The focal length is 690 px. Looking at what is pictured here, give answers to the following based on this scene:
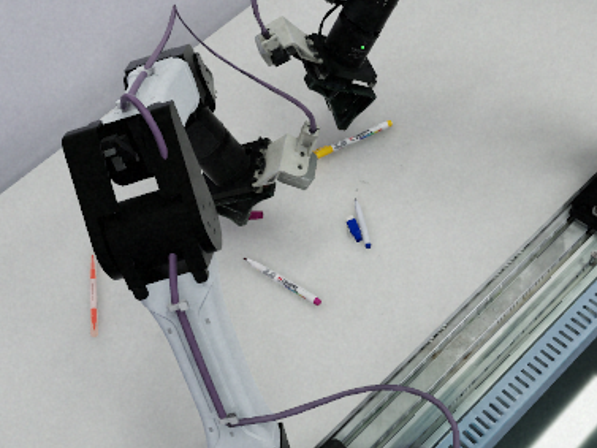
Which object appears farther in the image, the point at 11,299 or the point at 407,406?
the point at 11,299

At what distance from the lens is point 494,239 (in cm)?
88.1

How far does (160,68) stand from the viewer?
0.685 meters

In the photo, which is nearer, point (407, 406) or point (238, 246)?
point (407, 406)

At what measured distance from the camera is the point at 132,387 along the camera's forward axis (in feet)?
2.920

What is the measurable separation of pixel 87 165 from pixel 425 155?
0.563 m

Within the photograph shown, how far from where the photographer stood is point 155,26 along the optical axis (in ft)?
4.035

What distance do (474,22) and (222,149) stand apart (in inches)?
20.99

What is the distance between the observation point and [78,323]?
97.0 cm

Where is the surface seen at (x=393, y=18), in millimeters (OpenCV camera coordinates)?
(161, -346, 1173)

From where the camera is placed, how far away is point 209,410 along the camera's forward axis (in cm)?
59.9

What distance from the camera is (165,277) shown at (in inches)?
22.16

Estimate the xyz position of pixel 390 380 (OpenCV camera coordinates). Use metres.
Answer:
(0.112, 0.191, 0.828)

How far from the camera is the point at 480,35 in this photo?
1098 mm

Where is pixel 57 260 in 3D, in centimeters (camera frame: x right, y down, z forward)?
(-36.0, 5.6, 104.7)

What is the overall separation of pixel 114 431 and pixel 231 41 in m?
0.704

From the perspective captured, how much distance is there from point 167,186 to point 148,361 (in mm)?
433

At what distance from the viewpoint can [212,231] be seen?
1.849 ft

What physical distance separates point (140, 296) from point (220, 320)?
0.230ft

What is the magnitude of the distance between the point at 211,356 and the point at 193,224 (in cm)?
11.9
